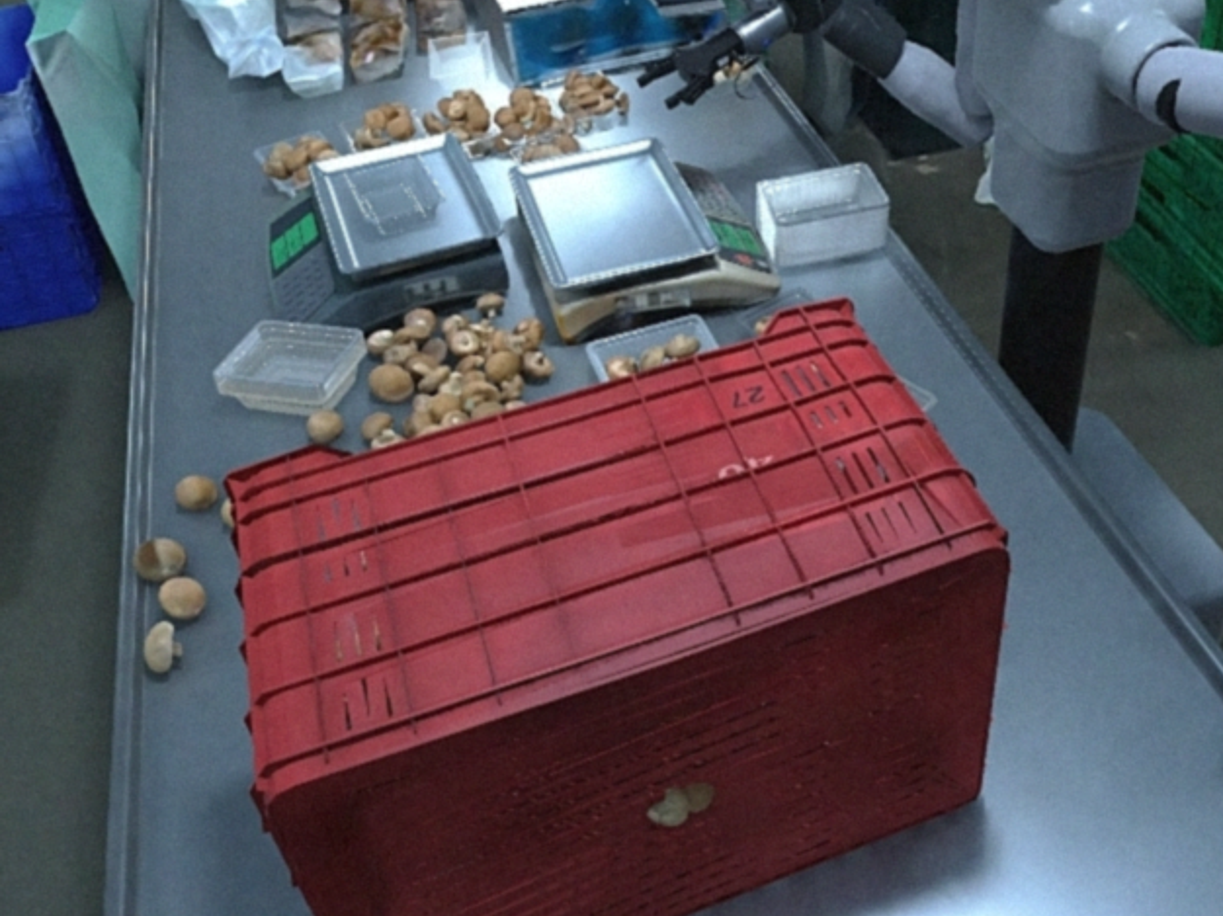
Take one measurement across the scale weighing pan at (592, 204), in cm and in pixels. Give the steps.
True size ~ 24.4 cm
Edge pixels: (529, 231), (691, 193)
Apparent size = sqrt((691 - 529)**2 + (231 - 193)**2) = 166 px
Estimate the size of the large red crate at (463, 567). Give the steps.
True size ~ 57.6 cm
Edge pixels: (256, 773), (976, 490)
Apparent size = sqrt((976 - 256)**2 + (773 - 490)**2) = 774 px
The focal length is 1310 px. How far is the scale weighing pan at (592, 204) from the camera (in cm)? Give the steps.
Depth = focal length * true size / apparent size = 1310 * 24.4 / 166 = 192.6 cm
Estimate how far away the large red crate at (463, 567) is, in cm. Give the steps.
Depth = focal length * true size / apparent size = 1310 * 57.6 / 774 = 97.5 cm
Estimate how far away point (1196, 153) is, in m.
2.79
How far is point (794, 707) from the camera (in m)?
1.06
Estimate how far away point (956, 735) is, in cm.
117.8
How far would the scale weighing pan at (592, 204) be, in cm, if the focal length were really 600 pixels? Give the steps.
Depth = focal length * true size / apparent size = 600 * 24.4 / 166 = 88.2 cm
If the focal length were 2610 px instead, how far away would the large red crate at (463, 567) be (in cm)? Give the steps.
Depth = focal length * true size / apparent size = 2610 * 57.6 / 774 = 194.2 cm
